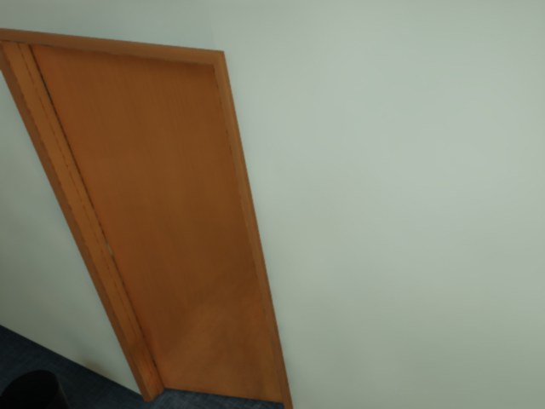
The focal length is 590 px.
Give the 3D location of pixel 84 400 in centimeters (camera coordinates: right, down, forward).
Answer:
(-104.3, 108.5, 326.1)

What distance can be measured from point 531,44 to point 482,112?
0.578 feet

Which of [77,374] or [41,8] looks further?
[77,374]

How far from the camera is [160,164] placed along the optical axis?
227.7cm

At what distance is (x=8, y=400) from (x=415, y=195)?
250.9 centimetres

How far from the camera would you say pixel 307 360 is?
2.153 meters

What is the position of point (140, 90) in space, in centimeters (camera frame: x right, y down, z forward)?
(-47.1, -40.5, 209.1)

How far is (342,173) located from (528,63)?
54.7cm

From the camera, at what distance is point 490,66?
3.860 ft

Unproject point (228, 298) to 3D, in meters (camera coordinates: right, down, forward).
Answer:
(-0.199, 0.426, 2.661)

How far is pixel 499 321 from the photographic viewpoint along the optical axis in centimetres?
155.5

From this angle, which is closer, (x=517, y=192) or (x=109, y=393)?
(x=517, y=192)

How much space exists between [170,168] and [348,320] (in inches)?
35.68

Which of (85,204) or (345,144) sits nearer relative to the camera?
(345,144)

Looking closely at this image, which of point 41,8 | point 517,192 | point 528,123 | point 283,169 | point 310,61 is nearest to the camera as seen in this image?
point 528,123

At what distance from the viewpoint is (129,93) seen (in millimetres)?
2109

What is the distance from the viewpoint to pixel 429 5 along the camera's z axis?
1.170 meters

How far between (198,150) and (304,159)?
0.707 metres

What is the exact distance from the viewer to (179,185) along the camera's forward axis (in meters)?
2.318

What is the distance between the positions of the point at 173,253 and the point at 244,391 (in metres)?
0.963

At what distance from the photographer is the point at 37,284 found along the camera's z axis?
10.176 ft

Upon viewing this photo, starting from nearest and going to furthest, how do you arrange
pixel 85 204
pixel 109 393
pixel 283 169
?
pixel 283 169 → pixel 85 204 → pixel 109 393

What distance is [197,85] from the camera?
6.632 feet
